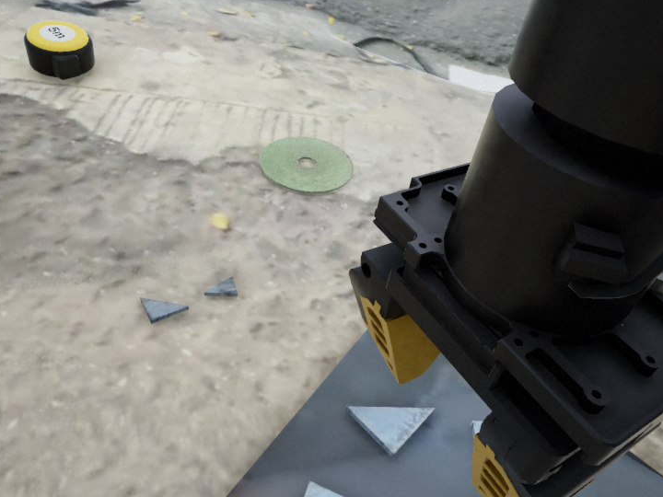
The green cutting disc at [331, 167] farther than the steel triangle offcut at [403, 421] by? 18cm
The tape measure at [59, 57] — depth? 47cm
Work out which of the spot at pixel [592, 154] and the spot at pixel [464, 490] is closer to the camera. the spot at pixel [592, 154]
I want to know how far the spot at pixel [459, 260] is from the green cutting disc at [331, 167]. 31cm
